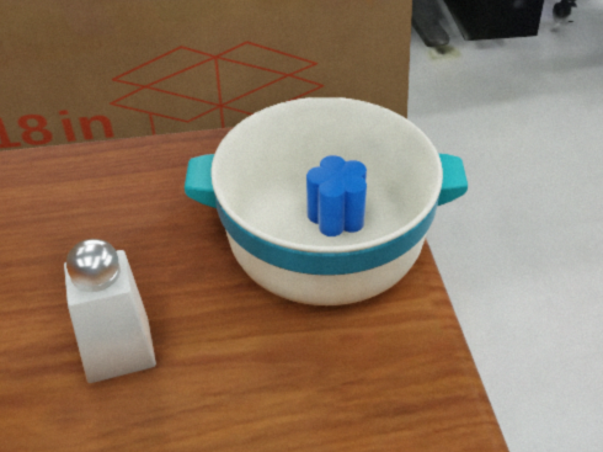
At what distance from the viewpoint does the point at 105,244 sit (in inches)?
14.56

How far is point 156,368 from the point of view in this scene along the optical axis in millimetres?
415

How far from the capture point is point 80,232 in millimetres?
487

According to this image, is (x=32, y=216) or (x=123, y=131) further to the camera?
(x=123, y=131)

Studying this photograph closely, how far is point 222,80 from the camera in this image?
21.07 inches

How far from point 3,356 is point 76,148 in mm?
173

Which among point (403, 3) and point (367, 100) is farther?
point (367, 100)

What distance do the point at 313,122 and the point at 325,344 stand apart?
0.148 meters

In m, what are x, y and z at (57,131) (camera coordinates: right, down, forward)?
(-0.172, -0.067, 0.548)

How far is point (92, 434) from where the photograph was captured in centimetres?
38.9

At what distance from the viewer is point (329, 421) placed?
0.390 m

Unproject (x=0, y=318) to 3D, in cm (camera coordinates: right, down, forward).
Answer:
(-16.7, 5.1, 44.1)

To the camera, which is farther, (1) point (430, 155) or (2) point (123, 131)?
(2) point (123, 131)

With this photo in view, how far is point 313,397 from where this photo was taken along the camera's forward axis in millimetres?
400

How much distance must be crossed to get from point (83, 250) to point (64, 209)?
0.146 m

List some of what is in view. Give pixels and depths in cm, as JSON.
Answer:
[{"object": "white salt shaker", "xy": [116, 334], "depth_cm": 38.9}, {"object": "blue block", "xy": [337, 191], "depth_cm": 45.1}]

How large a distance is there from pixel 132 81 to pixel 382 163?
181 millimetres

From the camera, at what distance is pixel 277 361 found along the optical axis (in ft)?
1.365
